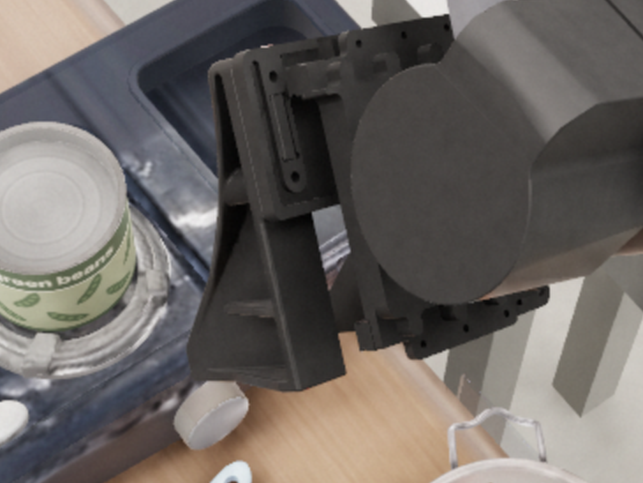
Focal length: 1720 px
### the point at (x=457, y=404) vs the point at (x=240, y=356), which is further away
Answer in a sentence.
The point at (x=457, y=404) is the more distant one.

### farther from camera: the point at (x=228, y=473) or the point at (x=591, y=335)? Answer in a sentence.
It's the point at (x=591, y=335).

### If I drew a straight line from the point at (x=591, y=335) to the point at (x=457, y=404), how long would it be? Tell me briefly.
Approximately 0.711 m.

### Which is farther out, the point at (x=617, y=318) or the point at (x=582, y=48)? Tell me briefly.
Probably the point at (x=617, y=318).

